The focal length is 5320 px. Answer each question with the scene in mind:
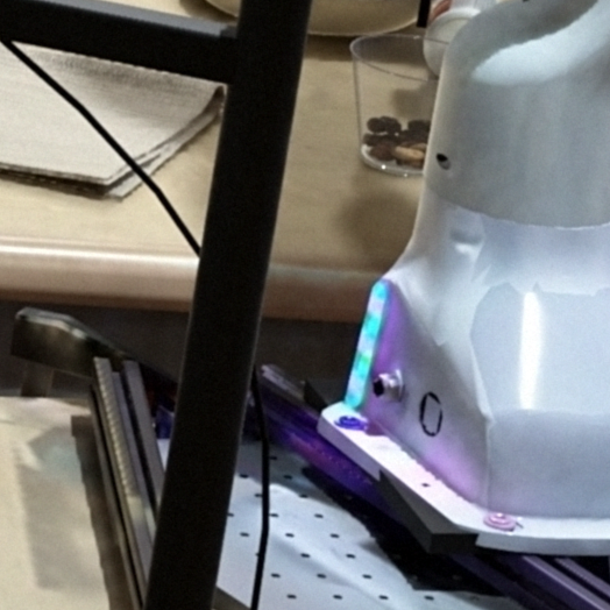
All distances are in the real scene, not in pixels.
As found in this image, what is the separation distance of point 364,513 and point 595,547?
14.1 cm

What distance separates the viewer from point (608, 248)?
279.5 centimetres

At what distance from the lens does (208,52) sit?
2.36m

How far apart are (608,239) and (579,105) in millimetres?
83

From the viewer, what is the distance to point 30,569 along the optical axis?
2.71 m

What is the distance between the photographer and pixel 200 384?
2.41 meters

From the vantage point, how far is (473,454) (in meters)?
2.75

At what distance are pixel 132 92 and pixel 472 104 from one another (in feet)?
1.88

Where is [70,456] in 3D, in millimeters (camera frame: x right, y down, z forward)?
(-126, 82, 2859)

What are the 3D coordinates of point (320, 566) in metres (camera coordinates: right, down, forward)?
(0.008, 0.134, 2.740)

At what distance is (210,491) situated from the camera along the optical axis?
2.42m

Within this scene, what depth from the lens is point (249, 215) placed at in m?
2.38

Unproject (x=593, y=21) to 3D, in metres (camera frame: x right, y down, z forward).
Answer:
(0.148, -0.146, 2.739)

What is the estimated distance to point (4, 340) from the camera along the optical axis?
3.09 meters

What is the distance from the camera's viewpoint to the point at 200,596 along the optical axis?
2445 mm
